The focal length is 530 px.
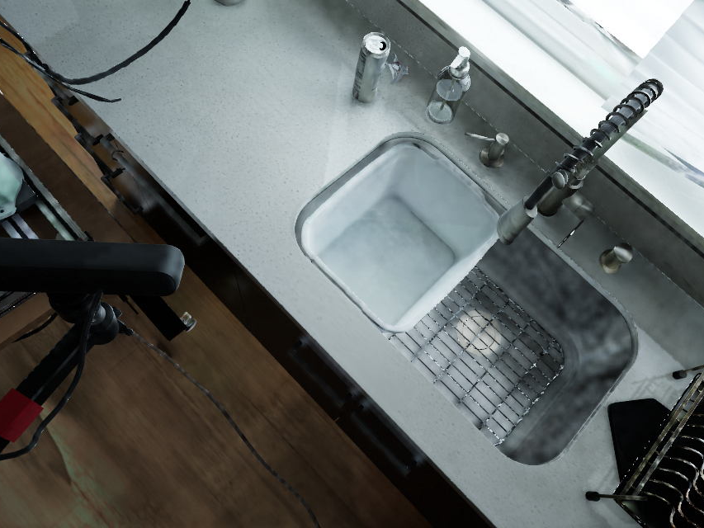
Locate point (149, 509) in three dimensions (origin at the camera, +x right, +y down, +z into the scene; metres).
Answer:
(-0.625, 0.759, 1.650)

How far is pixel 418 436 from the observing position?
93.4 cm

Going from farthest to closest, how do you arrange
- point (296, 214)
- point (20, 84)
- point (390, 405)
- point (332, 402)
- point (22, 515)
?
1. point (20, 84)
2. point (22, 515)
3. point (332, 402)
4. point (296, 214)
5. point (390, 405)

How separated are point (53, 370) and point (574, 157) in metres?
0.64

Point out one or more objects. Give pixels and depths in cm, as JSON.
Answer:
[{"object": "cabinet", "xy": [321, 382], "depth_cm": 117.1}, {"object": "metal drink can", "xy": [370, 64], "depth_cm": 106.4}, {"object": "glass soap dispenser bottle", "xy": [444, 91], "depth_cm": 108.1}, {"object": "sink grid", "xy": [481, 421], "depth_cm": 117.8}, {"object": "white tub", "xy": [393, 217], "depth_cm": 133.6}]

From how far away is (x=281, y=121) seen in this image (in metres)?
1.14

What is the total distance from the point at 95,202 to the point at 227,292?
0.46m

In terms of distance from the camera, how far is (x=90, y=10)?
1.18m

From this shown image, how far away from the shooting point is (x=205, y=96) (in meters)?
1.14

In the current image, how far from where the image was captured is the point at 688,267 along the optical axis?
1.05 metres

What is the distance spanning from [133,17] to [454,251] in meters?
0.91

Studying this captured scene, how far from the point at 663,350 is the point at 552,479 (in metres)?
0.36

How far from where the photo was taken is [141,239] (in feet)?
6.43

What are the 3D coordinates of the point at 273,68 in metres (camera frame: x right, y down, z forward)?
(-0.174, -0.434, 1.184)

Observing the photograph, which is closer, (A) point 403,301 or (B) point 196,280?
(A) point 403,301

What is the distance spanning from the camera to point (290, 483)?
5.650ft

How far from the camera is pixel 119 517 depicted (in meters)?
1.63
